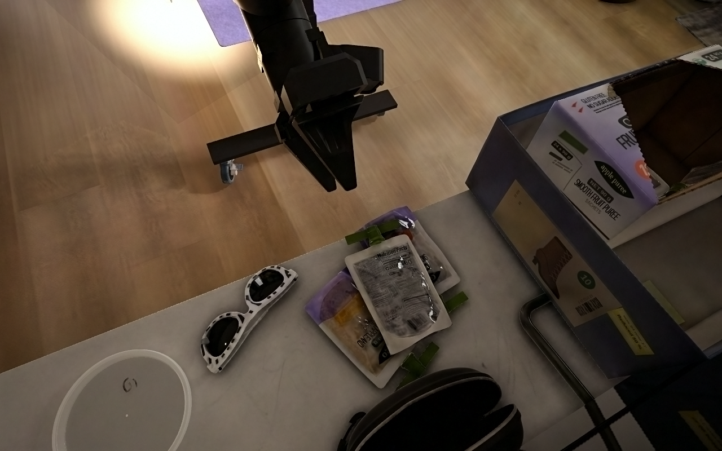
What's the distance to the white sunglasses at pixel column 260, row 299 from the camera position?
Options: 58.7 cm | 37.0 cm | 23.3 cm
37.0 cm
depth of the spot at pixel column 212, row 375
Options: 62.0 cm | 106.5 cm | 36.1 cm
36.1 cm
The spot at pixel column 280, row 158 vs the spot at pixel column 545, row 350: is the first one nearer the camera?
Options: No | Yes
No
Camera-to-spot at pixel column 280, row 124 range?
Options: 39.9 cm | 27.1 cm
39.9 cm
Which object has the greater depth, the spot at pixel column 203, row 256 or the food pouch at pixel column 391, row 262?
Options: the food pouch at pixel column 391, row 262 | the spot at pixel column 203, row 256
the spot at pixel column 203, row 256
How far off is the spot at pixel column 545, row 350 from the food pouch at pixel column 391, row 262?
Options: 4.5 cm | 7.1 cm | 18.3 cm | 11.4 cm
18.3 cm
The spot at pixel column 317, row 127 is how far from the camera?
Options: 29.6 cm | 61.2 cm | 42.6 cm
29.6 cm
